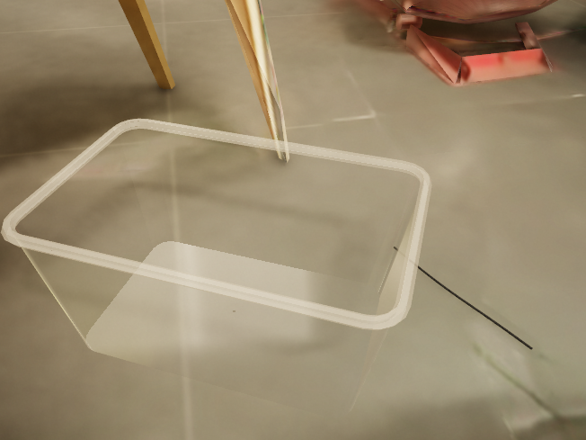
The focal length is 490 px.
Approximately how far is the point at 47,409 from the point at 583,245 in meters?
0.661

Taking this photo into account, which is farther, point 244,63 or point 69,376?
point 244,63

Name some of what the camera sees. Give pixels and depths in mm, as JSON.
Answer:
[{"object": "clear plastic tub", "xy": [180, 290], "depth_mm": 385}]

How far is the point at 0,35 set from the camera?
1.209 metres

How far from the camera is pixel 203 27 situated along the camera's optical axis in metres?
1.272

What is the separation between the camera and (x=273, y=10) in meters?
1.386

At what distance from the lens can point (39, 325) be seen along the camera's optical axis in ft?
1.767

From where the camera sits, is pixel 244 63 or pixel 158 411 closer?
pixel 158 411

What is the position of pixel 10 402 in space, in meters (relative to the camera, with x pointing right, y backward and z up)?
(-0.271, -0.468, -0.175)

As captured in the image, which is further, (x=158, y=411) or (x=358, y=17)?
(x=358, y=17)

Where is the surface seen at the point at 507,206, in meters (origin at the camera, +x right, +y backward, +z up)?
(0.309, -0.716, 0.019)

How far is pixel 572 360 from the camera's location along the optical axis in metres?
0.517

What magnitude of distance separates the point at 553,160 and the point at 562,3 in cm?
93.2

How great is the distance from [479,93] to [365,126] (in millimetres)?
283

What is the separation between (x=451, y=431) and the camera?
1.494 feet

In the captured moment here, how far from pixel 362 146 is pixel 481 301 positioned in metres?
0.355

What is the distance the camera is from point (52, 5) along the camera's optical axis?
1392 mm

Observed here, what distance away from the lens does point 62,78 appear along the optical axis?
3.359 feet
